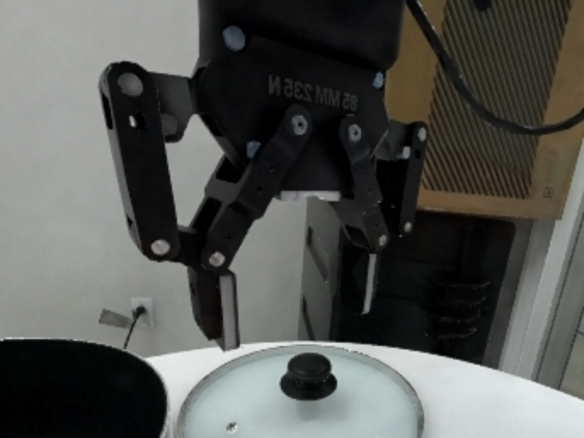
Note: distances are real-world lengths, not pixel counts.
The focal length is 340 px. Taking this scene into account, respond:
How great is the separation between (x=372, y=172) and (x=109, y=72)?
97 mm

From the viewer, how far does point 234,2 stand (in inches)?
4.96

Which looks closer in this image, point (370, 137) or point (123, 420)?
point (370, 137)

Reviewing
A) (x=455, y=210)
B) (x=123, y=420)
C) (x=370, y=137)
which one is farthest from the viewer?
(x=455, y=210)

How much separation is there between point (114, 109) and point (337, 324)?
1.815 feet

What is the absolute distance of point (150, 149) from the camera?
125mm

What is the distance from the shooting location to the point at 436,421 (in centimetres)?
30.2

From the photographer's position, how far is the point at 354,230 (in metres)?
0.188

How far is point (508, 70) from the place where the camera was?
47.6 cm

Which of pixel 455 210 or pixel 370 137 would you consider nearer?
pixel 370 137

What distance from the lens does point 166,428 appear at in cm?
18.2

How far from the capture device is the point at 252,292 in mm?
1288

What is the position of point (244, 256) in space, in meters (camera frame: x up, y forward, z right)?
(-0.160, 1.273, -0.133)

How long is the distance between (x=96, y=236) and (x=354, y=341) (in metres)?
0.970

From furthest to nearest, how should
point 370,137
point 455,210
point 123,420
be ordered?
point 455,210
point 123,420
point 370,137

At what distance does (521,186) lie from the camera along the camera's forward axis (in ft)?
1.613

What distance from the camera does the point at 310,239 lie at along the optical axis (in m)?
1.023

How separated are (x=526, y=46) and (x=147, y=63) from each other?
1.026m

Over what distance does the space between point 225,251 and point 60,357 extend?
22.8cm

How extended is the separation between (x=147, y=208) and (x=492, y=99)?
0.513 metres

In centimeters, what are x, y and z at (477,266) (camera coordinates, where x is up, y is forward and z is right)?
(-9.7, 60.1, 37.0)

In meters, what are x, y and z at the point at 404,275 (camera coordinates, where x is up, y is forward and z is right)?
(-0.111, 0.598, 0.218)
